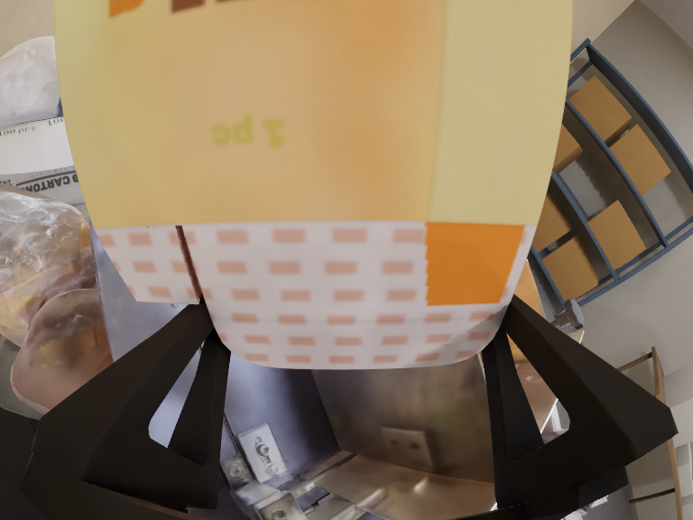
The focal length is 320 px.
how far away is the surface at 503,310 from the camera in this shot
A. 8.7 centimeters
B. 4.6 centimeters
A.

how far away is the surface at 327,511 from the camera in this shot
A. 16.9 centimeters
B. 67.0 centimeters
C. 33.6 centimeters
A.

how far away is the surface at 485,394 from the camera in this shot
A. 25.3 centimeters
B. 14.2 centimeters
B.

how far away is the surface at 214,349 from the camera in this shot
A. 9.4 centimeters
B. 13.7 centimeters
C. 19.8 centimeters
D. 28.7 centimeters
A.

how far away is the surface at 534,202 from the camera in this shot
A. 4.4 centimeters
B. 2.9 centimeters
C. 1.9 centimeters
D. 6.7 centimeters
D.

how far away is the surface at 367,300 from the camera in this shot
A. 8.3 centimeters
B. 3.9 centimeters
A.

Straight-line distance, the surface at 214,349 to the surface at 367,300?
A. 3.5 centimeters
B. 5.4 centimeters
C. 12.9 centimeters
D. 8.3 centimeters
B.

